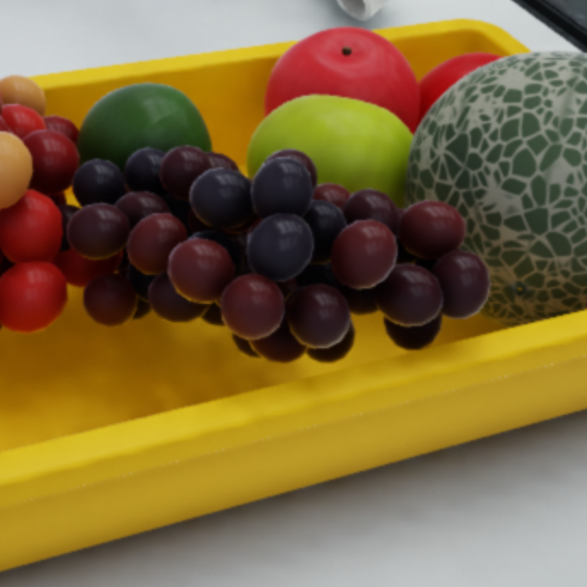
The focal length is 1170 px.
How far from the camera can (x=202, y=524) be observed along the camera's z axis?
43.2 centimetres

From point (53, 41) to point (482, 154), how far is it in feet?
1.175

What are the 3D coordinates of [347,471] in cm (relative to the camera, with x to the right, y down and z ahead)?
(2.0, 6.8, 45.5)

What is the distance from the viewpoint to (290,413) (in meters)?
0.392

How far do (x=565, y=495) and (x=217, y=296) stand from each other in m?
0.165

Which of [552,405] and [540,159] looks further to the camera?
[552,405]

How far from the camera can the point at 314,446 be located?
1.423 ft

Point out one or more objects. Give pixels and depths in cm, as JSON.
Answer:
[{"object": "dark purple grapes", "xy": [191, 256], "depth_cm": 38.6}]

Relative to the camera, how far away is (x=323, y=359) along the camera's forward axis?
0.441 m

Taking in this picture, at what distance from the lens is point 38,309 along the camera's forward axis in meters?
0.443

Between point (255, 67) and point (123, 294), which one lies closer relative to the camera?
point (123, 294)

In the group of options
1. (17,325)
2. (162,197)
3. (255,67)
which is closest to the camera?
(17,325)

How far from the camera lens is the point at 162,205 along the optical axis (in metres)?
0.450

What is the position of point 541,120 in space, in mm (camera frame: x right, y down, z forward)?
(95, -67, 452)

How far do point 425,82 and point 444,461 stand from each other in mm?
200

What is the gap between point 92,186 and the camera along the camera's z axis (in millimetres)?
455

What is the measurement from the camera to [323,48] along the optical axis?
1.817 ft

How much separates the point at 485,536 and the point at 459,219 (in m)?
0.118
